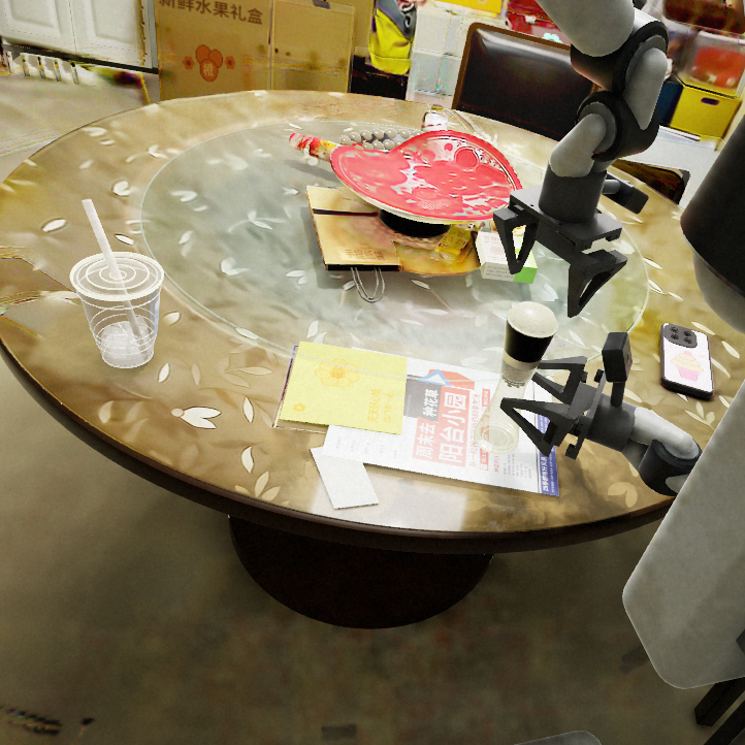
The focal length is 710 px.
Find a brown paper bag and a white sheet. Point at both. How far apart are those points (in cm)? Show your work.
Brown paper bag: at (358, 225), depth ≈ 117.8 cm
White sheet: at (354, 483), depth ≈ 79.9 cm
Offset across the image ≈ 37.3 cm
Depth offset = 117.8 − 79.9 = 37.9 cm
Distance = √(offset across the image² + depth offset²) = √(37.3² + 37.9²) = 53.2 cm
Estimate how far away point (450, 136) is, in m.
1.269
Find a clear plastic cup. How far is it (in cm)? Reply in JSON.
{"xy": [129, 344], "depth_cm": 84.4}
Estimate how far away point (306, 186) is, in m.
1.248
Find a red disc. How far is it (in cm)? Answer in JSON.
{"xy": [427, 177], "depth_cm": 119.0}
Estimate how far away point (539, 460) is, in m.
0.885
